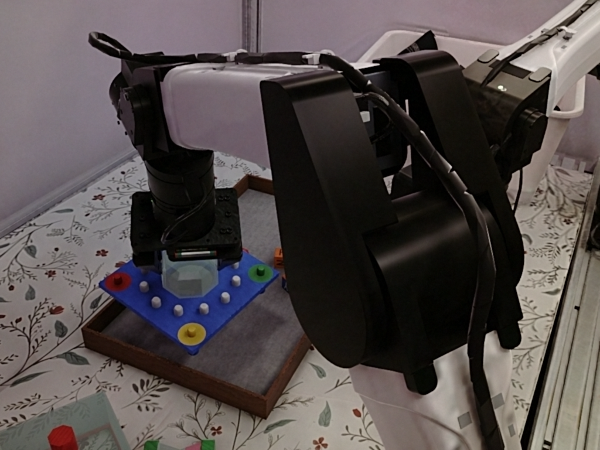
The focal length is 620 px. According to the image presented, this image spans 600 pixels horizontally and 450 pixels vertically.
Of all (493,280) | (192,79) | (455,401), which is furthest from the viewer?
(192,79)

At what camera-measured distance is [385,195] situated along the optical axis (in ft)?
0.820

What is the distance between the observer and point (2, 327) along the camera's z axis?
0.716 m

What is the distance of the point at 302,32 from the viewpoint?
129.2 centimetres

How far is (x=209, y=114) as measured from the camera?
376mm

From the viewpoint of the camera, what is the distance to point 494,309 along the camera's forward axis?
0.880ft

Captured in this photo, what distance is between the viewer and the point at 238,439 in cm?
60.3

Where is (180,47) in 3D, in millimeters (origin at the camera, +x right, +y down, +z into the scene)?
(-223, -332, 1152)

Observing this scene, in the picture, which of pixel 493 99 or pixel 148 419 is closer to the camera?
pixel 493 99

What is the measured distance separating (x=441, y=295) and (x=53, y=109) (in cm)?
81.3

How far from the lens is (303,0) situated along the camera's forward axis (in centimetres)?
125.5

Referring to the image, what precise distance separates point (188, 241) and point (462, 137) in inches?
13.94

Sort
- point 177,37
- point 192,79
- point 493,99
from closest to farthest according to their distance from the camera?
1. point 192,79
2. point 493,99
3. point 177,37

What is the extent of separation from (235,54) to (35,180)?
0.660m

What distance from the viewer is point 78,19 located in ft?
2.992

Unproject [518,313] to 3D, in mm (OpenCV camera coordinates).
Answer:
(97, 39, 274)

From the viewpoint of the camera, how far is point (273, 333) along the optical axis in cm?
71.7

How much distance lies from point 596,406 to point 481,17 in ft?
2.384

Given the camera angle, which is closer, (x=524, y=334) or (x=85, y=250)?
(x=524, y=334)

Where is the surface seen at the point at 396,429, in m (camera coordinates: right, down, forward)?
(0.043, 0.091, 0.275)

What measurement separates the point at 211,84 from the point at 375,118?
4.73 inches

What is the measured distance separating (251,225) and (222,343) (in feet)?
0.787
